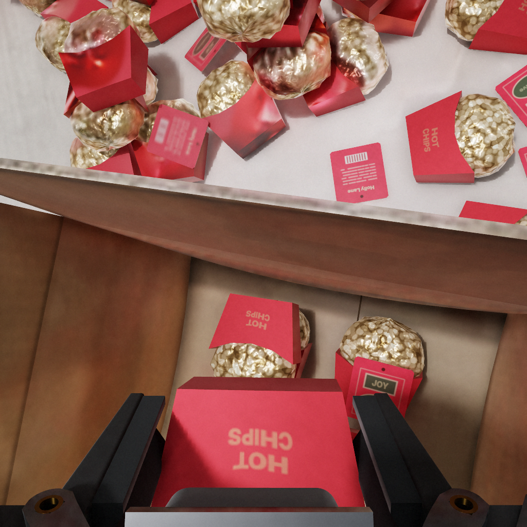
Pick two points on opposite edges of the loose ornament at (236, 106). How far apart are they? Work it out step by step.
Actual span ≈ 8.8 cm
Edge pixels: (211, 72), (263, 142)
Span in pixels = √((263 - 211)² + (142 - 72)²) = 87 px
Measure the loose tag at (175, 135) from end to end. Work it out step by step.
Actual span ≈ 5.6 cm
Edge pixels: (152, 127), (201, 145)
Span in pixels = √((201 - 152)² + (145 - 127)²) = 52 px
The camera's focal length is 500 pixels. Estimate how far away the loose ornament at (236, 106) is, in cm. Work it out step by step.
Depth = focal length · actual span / span in pixels = 500 · 8.8 / 87 = 50.6 cm
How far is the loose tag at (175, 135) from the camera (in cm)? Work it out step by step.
Depth = focal length · actual span / span in pixels = 500 · 5.6 / 52 = 53.8 cm
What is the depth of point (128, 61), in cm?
45.1
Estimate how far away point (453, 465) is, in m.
0.439
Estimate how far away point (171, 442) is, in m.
0.167
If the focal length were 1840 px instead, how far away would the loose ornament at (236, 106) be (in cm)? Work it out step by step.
Depth = focal length · actual span / span in pixels = 1840 · 8.8 / 87 = 186.1 cm
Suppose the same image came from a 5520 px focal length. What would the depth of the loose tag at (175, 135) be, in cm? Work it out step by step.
Depth = focal length · actual span / span in pixels = 5520 · 5.6 / 52 = 594.5 cm
